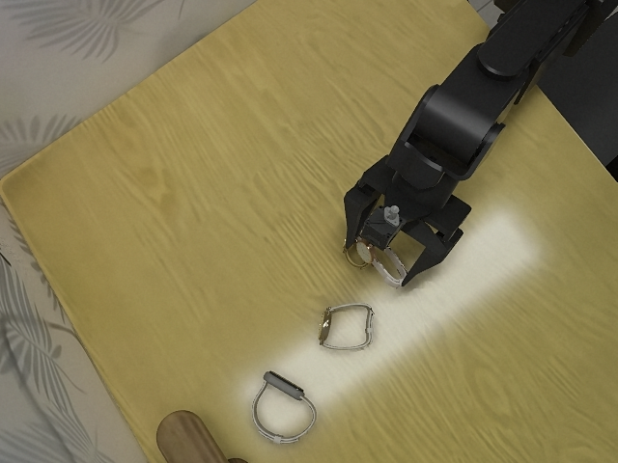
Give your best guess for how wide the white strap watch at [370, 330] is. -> 59 mm
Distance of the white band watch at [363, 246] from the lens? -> 707 mm
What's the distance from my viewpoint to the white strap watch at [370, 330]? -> 739 mm
